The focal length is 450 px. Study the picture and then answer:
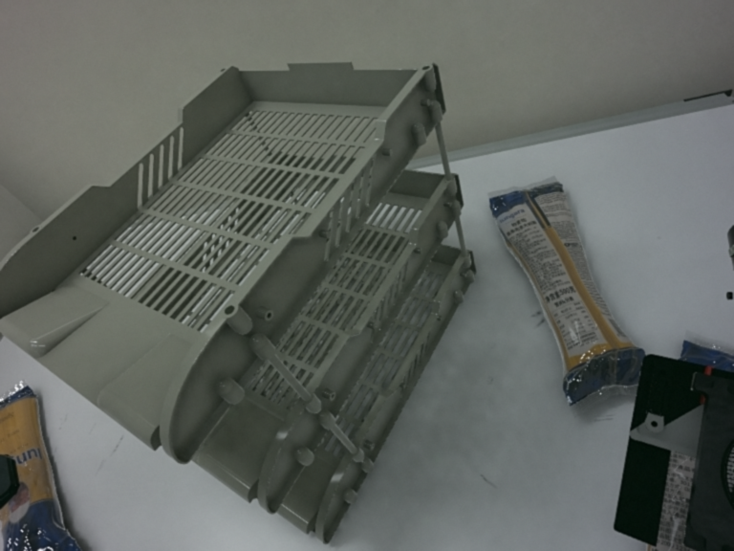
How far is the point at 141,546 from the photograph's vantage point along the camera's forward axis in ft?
1.456

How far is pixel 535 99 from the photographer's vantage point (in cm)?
64.5

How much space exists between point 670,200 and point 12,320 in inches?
25.58

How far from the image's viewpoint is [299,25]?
1.914 feet

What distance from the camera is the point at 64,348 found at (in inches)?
12.47

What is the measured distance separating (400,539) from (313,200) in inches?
11.45

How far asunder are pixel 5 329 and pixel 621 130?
2.346ft

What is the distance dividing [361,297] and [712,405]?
263 mm

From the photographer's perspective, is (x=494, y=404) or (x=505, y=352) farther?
(x=505, y=352)

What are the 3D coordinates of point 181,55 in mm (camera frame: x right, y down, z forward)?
(-254, -301, 620)

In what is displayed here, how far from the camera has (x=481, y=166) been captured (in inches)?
25.73

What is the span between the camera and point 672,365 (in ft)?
0.853

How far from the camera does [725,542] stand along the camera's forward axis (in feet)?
0.703

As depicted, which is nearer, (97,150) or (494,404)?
(494,404)

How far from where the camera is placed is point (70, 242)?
0.381 metres

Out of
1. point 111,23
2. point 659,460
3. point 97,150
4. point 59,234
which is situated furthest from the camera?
point 97,150

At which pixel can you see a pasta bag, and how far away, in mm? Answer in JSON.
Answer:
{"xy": [585, 350], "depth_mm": 400}

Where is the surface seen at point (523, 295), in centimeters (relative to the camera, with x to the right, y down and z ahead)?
(17.1, 2.2, 49.7)
